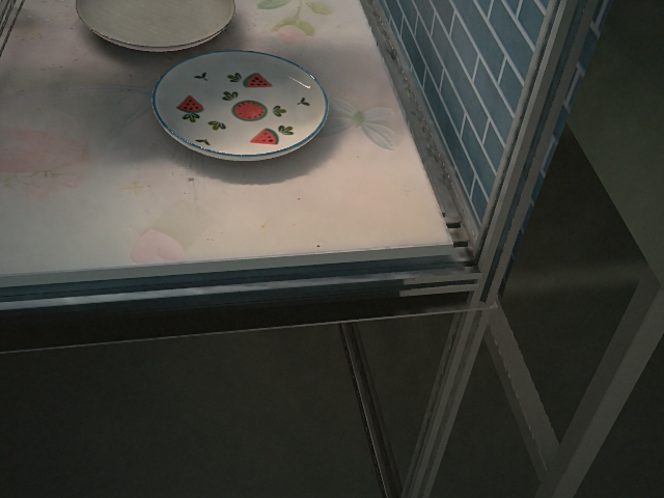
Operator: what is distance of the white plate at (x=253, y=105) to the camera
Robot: 1.122 metres.
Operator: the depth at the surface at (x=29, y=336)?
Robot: 0.959 metres.
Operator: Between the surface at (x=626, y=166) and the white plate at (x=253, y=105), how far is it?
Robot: 0.467 metres.
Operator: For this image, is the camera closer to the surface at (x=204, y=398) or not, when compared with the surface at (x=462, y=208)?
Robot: No.
